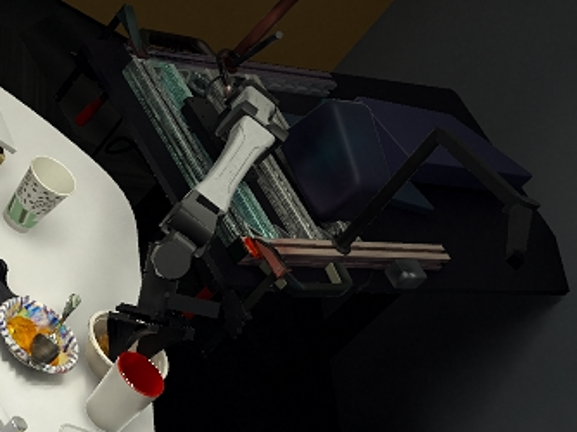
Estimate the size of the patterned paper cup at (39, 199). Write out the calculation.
True size ≈ 13.5 cm
Edges: (20, 233), (60, 163)
Apparent size = sqrt((60 - 20)^2 + (233 - 163)^2) = 81 px
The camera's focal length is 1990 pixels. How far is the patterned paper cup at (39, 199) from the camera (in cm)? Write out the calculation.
Depth = focal length * true size / apparent size = 1990 * 13.5 / 81 = 331.7 cm
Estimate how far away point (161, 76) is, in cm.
378.1
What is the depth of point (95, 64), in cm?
370.3
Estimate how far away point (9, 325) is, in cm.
314.4
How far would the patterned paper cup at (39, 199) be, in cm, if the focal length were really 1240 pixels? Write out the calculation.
Depth = focal length * true size / apparent size = 1240 * 13.5 / 81 = 206.7 cm
